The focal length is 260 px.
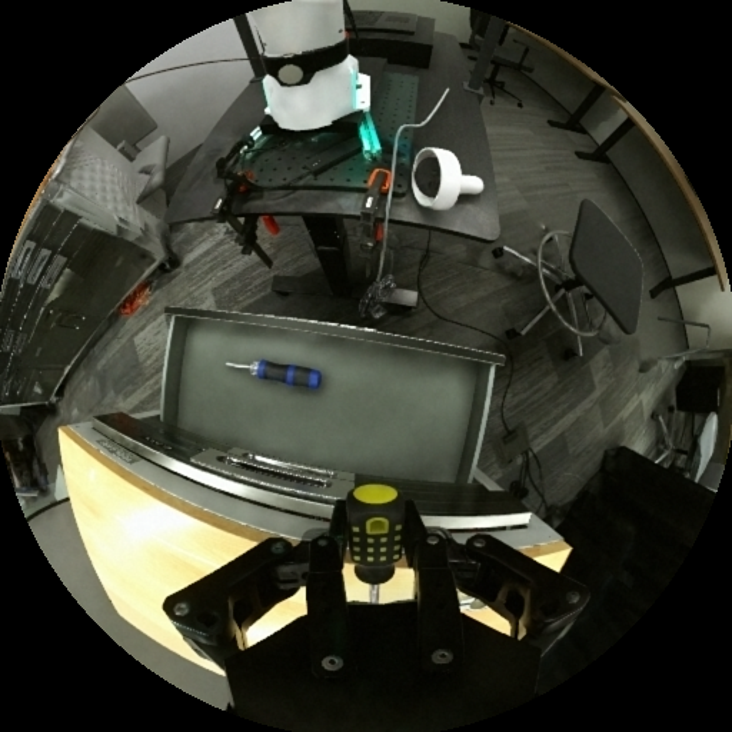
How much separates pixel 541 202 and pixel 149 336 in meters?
2.389

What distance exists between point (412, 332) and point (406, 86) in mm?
884

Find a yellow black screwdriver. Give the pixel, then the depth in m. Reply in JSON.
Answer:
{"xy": [383, 531], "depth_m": 0.102}

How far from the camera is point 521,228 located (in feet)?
3.510

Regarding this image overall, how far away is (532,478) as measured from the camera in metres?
1.043

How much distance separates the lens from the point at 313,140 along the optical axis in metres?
0.312

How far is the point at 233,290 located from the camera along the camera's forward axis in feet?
3.461

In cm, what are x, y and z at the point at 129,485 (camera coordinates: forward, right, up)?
(17.2, -25.6, -12.9)

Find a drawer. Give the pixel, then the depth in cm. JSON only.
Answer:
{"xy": [310, 489], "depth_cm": 25.2}

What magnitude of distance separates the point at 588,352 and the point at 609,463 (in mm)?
705

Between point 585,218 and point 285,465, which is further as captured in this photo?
point 585,218

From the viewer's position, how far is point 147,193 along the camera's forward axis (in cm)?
64.5

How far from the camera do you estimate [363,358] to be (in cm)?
45.5

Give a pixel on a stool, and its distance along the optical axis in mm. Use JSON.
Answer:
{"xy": [599, 250], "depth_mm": 568}

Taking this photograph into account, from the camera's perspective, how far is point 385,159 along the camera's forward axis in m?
0.312

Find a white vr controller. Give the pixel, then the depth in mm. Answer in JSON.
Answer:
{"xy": [436, 188], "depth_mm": 299}

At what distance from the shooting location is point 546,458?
41.15 inches

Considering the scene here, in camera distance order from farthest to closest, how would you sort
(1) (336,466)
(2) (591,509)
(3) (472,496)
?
(2) (591,509) → (1) (336,466) → (3) (472,496)

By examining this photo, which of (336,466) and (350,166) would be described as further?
(336,466)

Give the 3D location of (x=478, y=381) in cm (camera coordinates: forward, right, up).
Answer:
(44.5, 20.8, -2.8)

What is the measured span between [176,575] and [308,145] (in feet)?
2.130
